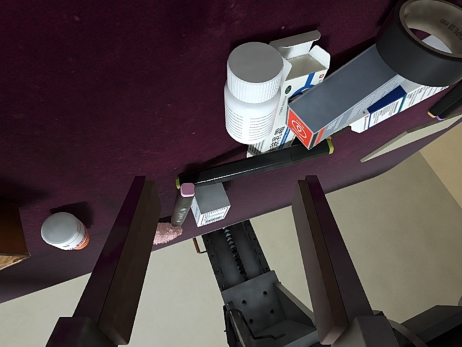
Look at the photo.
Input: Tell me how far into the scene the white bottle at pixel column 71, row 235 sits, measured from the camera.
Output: around 22.4 cm
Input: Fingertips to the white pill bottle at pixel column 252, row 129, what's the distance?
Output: around 7.7 cm
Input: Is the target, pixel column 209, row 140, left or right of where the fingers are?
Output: left
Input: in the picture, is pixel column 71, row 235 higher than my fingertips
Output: no
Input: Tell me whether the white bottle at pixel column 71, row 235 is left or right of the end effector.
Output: left
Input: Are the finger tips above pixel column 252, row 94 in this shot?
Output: no
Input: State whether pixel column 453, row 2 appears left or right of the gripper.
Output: right
